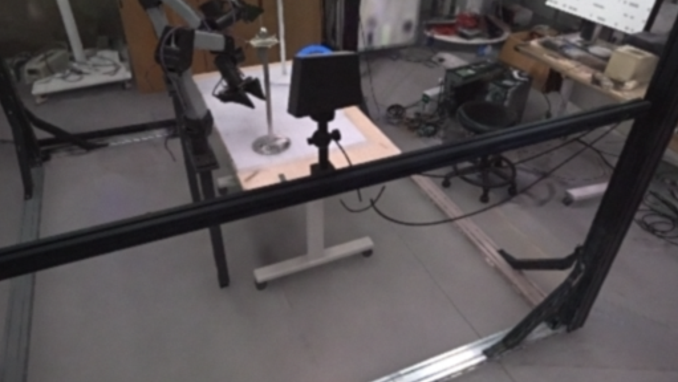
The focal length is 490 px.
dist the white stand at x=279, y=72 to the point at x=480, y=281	1.32m
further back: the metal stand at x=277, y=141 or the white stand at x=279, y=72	the white stand
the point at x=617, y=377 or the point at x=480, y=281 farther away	the point at x=480, y=281
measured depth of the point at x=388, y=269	2.19m
